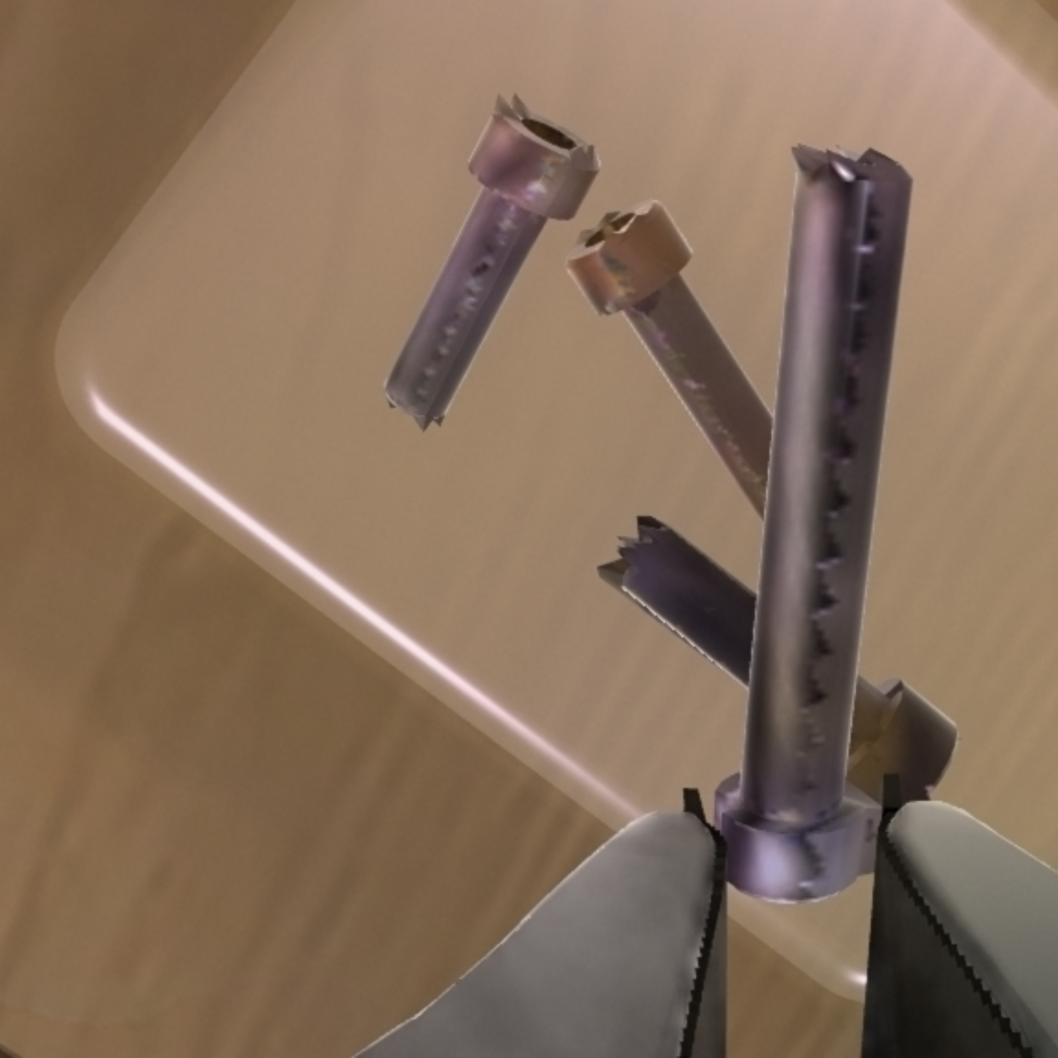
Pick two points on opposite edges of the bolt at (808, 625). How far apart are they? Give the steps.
Actual size ≈ 3.5 cm
Endpoints: (791, 903), (839, 145)
Size in pixels = √((839 − 791)² + (903 − 145)²) = 760 px
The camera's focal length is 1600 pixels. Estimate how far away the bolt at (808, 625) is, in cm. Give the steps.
Depth = focal length × actual size / size in pixels = 1600 × 3.5 / 760 = 7.4 cm
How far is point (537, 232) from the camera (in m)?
0.12
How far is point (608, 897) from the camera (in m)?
0.06
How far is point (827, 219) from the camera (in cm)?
6.9
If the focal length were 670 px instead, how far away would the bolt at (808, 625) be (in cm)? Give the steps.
Depth = focal length × actual size / size in pixels = 670 × 3.5 / 760 = 3.1 cm
